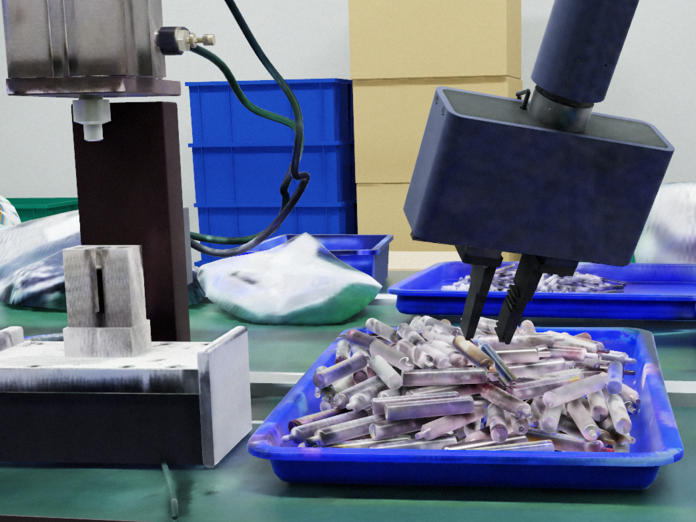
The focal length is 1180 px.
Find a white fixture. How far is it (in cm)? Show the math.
Position in the image: (100, 356)
Edges: (124, 244), (124, 463)
Apparent span = 463 - 244 = 219 px
Real span ≈ 14.6 cm
Distance from the camera = focal length · real span / apparent span = 1180 · 14.6 / 219 = 78.7 cm
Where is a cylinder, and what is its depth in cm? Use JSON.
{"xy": [327, 438], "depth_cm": 72.1}
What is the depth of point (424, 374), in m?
0.770
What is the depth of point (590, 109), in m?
0.704
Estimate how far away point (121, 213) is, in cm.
84.0
